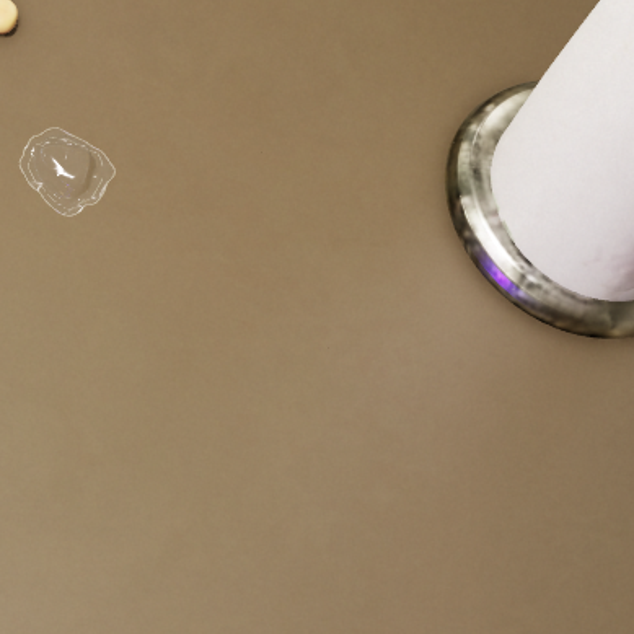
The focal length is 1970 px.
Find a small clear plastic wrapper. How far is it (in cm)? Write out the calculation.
Pixel: (52, 173)
Endpoints: (36, 138), (97, 200)
Size in the image = sqrt((97 - 36)**2 + (200 - 138)**2) = 87 px
True size ~ 4.9 cm
Depth = focal length * true size / size in the image = 1970 * 4.9 / 87 = 111.0 cm
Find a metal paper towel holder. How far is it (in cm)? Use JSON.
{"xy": [460, 188], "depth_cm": 117.4}
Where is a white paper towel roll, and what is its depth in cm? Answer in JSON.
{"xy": [621, 212], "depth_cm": 109.6}
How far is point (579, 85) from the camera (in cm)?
107.2
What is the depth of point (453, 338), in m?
1.14
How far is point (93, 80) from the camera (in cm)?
112.1
